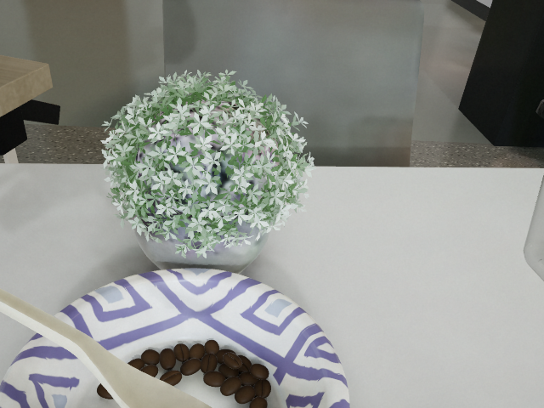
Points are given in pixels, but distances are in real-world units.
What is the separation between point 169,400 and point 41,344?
0.082m

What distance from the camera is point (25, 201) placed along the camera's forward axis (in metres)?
0.373

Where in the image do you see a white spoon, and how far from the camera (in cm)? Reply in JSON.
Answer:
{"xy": [119, 372], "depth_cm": 17.3}

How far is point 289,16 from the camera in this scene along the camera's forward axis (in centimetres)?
81.3

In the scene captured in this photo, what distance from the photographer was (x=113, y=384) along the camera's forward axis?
163mm

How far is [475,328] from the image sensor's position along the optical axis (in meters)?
0.306

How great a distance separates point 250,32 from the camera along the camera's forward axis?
31.57 inches

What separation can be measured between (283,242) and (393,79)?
2.060ft

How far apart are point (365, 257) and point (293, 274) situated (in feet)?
0.190

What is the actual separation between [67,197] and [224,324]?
18.5 cm

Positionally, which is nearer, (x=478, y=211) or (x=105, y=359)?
(x=105, y=359)

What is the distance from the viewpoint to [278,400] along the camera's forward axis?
249mm

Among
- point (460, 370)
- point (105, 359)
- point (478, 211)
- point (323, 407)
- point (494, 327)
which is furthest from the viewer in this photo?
point (478, 211)

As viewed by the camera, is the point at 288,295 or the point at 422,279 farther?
the point at 422,279

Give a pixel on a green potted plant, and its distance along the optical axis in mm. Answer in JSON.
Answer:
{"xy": [217, 164], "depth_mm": 249}

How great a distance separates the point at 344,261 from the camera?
0.349m

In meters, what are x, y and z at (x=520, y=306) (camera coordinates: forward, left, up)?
(0.326, -0.166, -0.068)

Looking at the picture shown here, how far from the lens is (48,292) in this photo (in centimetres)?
30.0

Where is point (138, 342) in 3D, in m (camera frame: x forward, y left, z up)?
(0.265, 0.071, -0.074)
